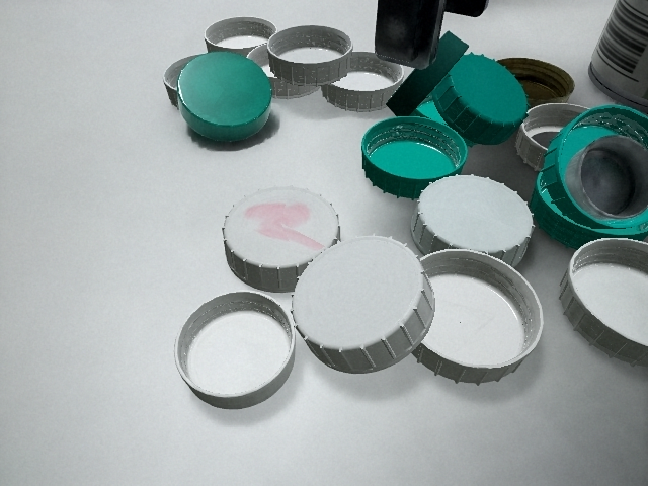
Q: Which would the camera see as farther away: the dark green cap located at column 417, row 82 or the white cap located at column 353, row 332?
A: the dark green cap
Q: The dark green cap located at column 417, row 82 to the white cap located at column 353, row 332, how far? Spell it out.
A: one hundred fifteen millimetres
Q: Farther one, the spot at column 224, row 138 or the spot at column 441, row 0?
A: the spot at column 224, row 138
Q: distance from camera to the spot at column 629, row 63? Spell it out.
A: two hundred twelve millimetres
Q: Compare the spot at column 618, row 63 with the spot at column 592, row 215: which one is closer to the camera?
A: the spot at column 592, row 215
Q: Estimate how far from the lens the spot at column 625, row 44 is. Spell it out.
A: two hundred twelve millimetres
